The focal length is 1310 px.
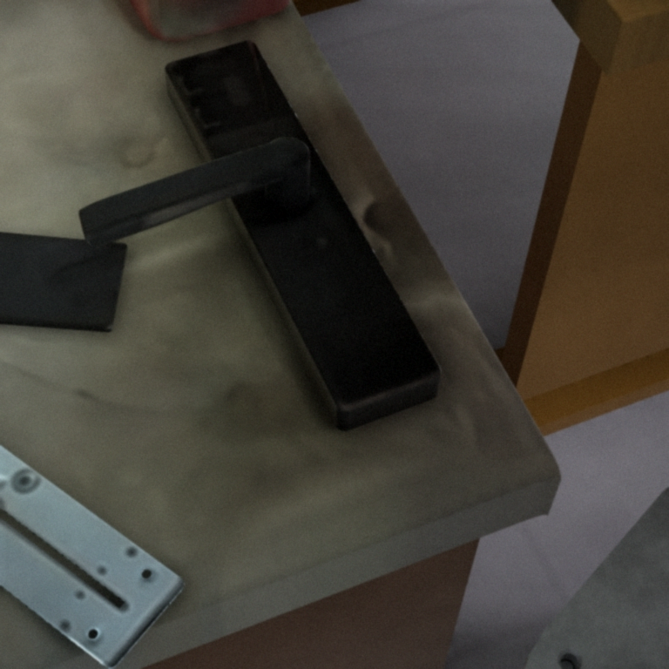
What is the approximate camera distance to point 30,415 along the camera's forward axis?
0.695 m

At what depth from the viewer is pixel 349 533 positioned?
669 millimetres

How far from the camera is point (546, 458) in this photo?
0.698m

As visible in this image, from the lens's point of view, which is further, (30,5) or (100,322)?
(30,5)

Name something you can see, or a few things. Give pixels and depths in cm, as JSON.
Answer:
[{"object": "silver mounting plate", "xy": [93, 548], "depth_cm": 65.1}]

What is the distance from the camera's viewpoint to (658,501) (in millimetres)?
734

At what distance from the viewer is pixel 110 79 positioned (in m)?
0.833

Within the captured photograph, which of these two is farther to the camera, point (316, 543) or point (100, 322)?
point (100, 322)

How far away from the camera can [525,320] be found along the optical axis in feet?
3.650

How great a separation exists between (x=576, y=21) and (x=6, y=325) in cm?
37.7

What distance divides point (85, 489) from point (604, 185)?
0.481 m

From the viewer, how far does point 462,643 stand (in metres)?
1.105

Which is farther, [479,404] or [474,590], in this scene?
[474,590]

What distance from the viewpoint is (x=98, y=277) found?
29.20 inches

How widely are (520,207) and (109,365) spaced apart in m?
0.745

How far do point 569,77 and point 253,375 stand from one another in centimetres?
88.3

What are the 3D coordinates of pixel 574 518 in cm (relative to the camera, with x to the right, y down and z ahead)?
(21.4, 16.4, 117.3)

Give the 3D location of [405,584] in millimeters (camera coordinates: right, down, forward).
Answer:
(44, 154, 807)
